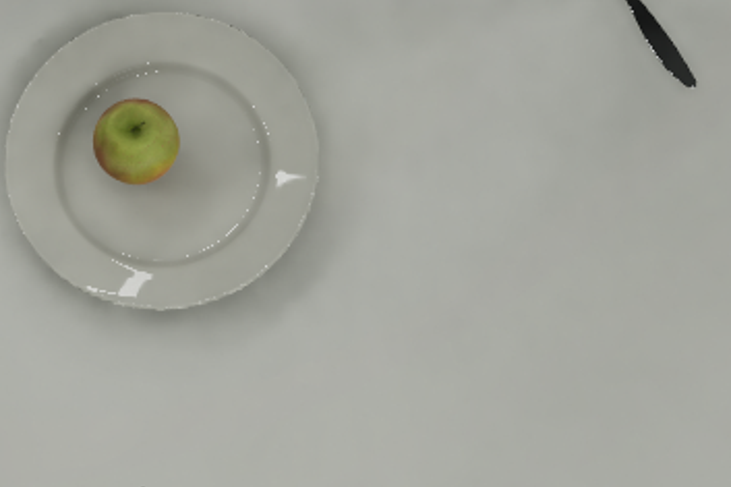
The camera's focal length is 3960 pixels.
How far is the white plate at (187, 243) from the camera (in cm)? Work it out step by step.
Physical size ≈ 25.3 cm
Opposite edges: (4, 161), (318, 161)
Apparent size = 318 - 4 = 314 px
Distance from the camera = focal length * physical size / apparent size = 3960 * 25.3 / 314 = 319.1 cm
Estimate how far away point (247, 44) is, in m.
3.227
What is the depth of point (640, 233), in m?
3.194
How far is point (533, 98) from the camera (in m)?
3.237
